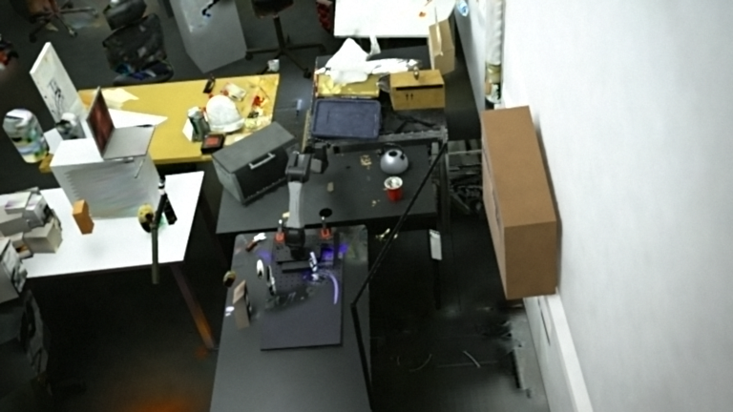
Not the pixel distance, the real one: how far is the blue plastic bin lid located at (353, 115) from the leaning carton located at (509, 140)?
3.5 ft.
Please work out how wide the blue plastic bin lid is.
1.2 ft.
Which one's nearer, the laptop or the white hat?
The laptop.
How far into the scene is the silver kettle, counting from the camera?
11.5 ft.
